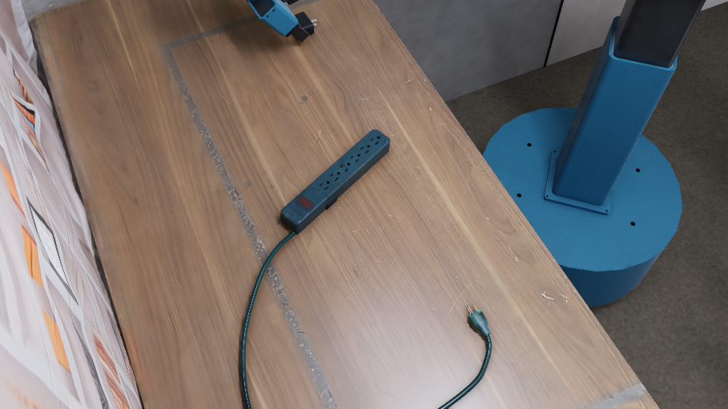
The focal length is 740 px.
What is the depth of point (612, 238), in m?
1.991
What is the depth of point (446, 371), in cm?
119.4
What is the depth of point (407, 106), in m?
1.523
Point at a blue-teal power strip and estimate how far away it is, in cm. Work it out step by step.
Pixel: (369, 145)
Edges: (285, 226), (386, 136)
Size in the image = √((386 - 285)² + (226 - 136)²) = 135 px
True size ≈ 26.8 cm
Distance = focal length · true size / size in the image = 740 · 26.8 / 135 = 146.9 cm
